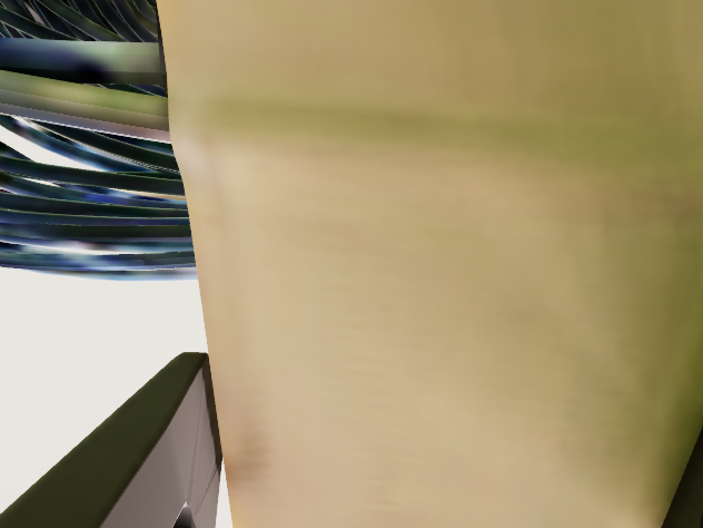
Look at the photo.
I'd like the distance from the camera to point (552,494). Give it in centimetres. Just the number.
7.8
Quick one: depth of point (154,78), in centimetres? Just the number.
6.2
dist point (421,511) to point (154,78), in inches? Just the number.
2.0
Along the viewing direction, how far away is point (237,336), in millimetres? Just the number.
72
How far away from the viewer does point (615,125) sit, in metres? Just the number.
0.053
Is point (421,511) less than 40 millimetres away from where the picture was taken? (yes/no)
No.
